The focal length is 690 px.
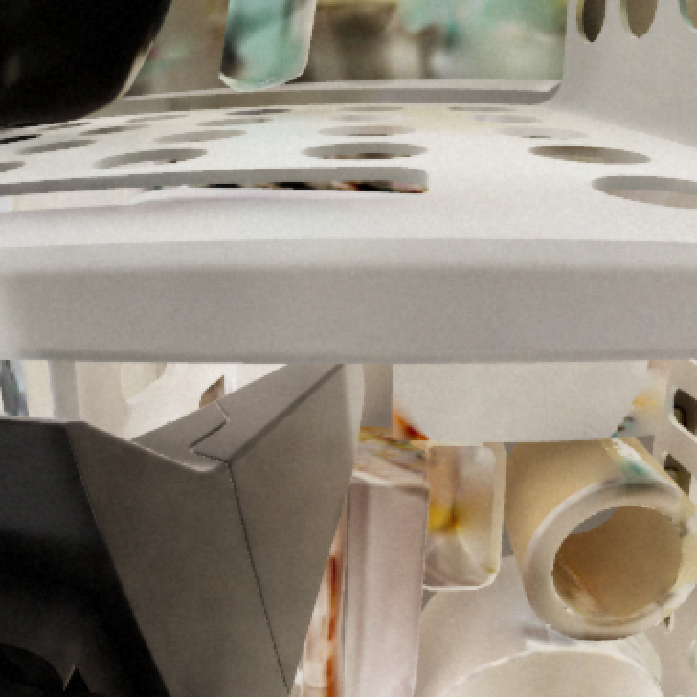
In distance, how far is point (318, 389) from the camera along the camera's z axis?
0.089 m

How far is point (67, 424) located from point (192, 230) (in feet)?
0.050

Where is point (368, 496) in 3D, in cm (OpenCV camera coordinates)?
(0.4, 3.0, 13.5)

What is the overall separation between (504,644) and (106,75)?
13.9 centimetres

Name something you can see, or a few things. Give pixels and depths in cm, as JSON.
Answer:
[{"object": "small beige tape roll", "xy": [563, 577], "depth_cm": 14.6}]

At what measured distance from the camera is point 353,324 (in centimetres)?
3.9

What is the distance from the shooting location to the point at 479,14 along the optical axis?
126mm

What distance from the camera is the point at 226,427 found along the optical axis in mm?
74

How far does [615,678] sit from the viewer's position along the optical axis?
132 mm

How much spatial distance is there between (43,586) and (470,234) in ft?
0.138

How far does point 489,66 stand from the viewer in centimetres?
13.1

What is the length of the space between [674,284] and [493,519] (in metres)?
0.127

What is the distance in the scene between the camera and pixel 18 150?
0.101 metres

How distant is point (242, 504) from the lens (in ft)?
0.224

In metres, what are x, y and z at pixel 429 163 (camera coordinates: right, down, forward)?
(0.008, -0.018, 0.066)
